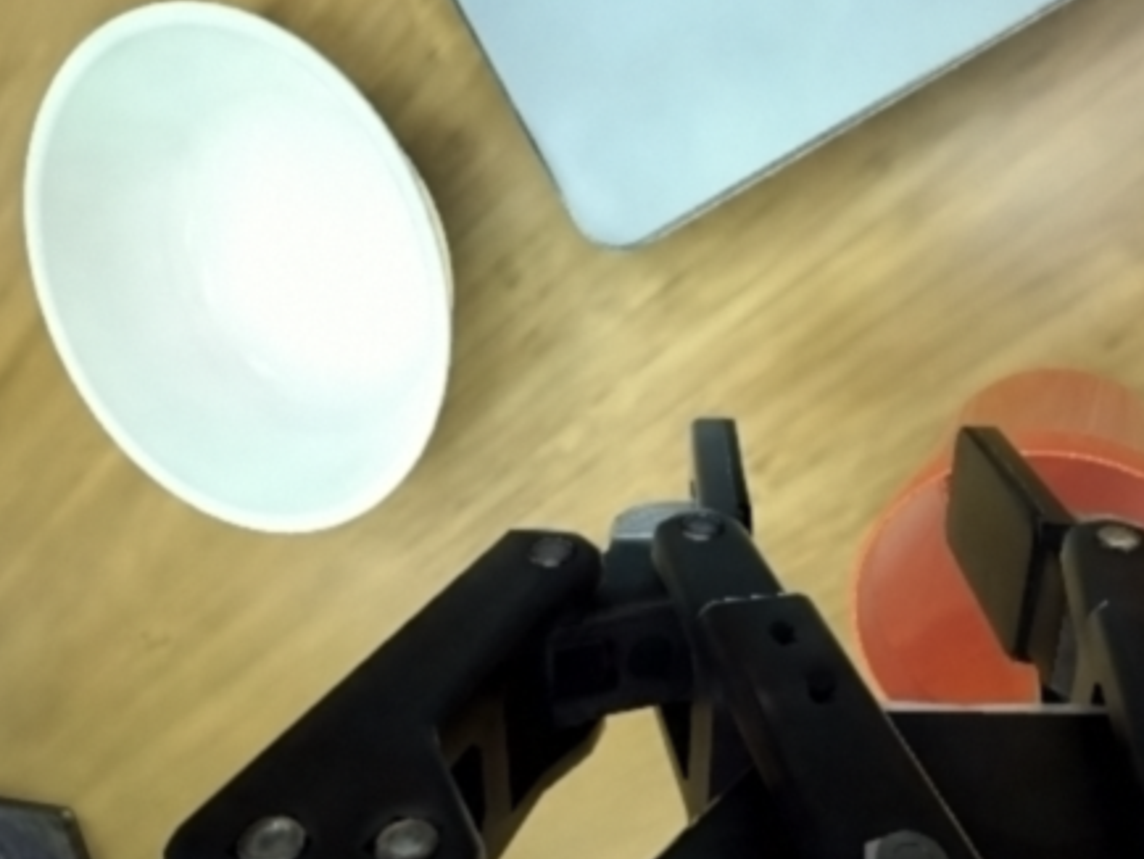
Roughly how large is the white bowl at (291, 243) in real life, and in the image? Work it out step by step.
True size ~ 15.7 cm
Edge pixels: (87, 39), (390, 493)
Size in the image = sqrt((390 - 87)**2 + (493 - 39)**2) = 546 px
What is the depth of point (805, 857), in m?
0.076
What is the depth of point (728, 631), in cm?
9.7
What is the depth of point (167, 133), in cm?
32.0
